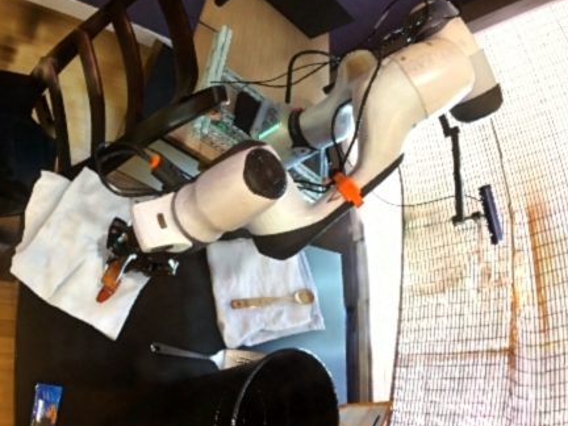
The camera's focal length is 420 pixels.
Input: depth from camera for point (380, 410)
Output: The range from the camera to point (380, 410) is 1.049 m.
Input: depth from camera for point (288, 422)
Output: The range from the camera to point (288, 422) is 0.780 m.
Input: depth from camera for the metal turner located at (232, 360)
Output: The range from the camera to the metal turner located at (232, 360) is 0.905 m.
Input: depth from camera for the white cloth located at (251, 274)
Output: The range from the camera to the white cloth located at (251, 274) is 1.021 m.
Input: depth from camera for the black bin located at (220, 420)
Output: The range from the camera to the black bin located at (220, 420) is 0.587 m.
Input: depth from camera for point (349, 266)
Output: The range from the camera to point (349, 266) is 1.994 m.
